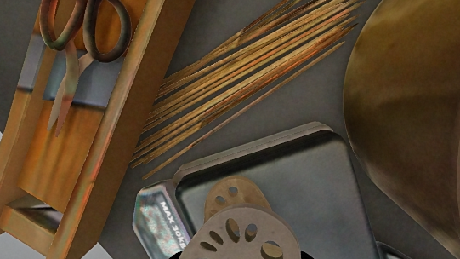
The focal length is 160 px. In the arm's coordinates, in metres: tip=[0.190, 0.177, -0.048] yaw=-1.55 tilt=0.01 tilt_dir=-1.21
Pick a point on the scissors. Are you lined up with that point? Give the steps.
Scissors: at (68, 89)
Where the gripper would land: (241, 217)
Offset right in the image ≈ -0.132 m
Offset up in the image ≈ 0.108 m
Image right, in the arm's axes = (cos(yaw), sin(yaw)) = (cos(-1.55), sin(-1.55)) = (0.021, -1.000)
Image up, in the arm's axes = (-sin(yaw), cos(yaw)) = (1.000, 0.021)
Move = offset right × image right + offset up × image up = -0.132 × (0.021, -1.000) + 0.108 × (1.000, 0.021) = (0.105, 0.134) m
New position = tip + move = (0.190, 0.177) + (0.105, 0.134) = (0.295, 0.311) m
Distance to move = √(0.105² + 0.134²) = 0.170 m
Lined up (within 0.02 m)? 0.170 ≥ 0.02, so no
